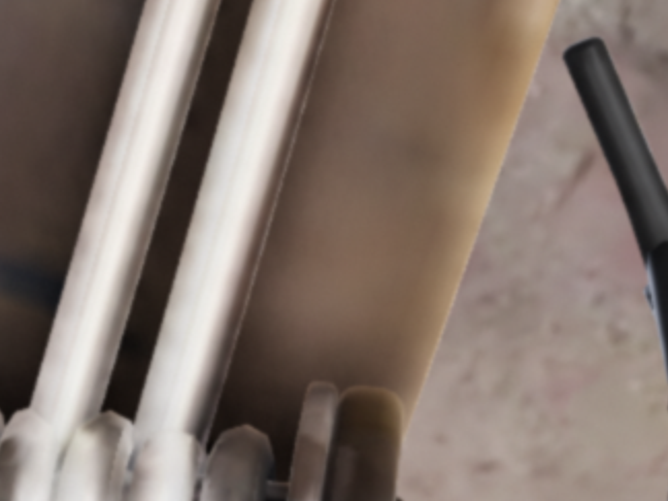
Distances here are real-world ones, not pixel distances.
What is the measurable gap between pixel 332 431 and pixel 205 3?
26mm

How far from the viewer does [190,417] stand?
114mm

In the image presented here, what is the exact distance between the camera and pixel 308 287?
125mm

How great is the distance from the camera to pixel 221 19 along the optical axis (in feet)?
0.388

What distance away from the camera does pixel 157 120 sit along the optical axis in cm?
11.0

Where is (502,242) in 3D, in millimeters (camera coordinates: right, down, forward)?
(100, -5, 1144)

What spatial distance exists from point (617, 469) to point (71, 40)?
1.103 meters

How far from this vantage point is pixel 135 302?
12.7 centimetres

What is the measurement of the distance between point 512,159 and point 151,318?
100.3cm

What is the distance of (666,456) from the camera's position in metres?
1.188

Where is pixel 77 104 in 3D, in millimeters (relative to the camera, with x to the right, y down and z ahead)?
(-17, -9, 122)

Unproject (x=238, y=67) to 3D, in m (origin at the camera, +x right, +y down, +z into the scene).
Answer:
(-0.006, -0.011, 0.111)

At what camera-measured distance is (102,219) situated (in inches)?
4.40

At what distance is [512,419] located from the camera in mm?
1191

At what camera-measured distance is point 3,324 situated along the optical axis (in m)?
0.129
